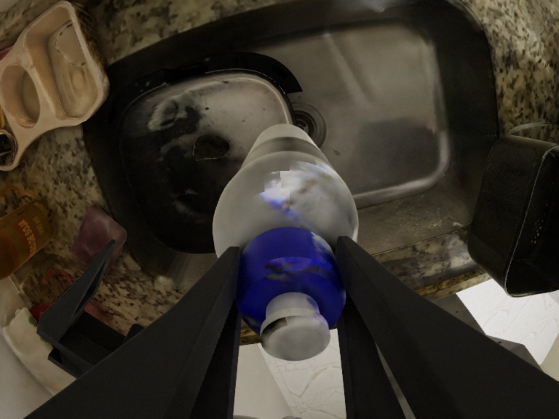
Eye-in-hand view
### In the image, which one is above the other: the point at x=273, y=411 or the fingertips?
The fingertips

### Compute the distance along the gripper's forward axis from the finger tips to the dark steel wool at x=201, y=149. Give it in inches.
Roughly 13.5 in

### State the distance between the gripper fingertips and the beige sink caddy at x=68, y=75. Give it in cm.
Roughly 36.1 cm

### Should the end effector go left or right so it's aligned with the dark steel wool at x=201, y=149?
Left

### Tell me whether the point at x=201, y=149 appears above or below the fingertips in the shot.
Above

